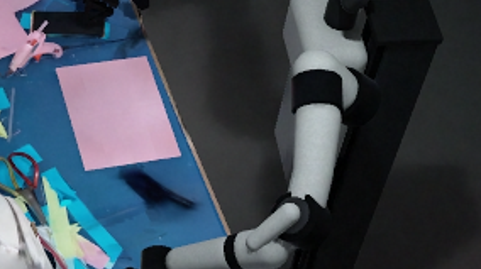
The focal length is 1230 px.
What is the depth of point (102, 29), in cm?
283.3
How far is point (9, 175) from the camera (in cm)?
255.4
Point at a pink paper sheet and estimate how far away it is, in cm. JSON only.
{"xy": [124, 124], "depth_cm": 267.4}
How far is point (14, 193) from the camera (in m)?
2.515
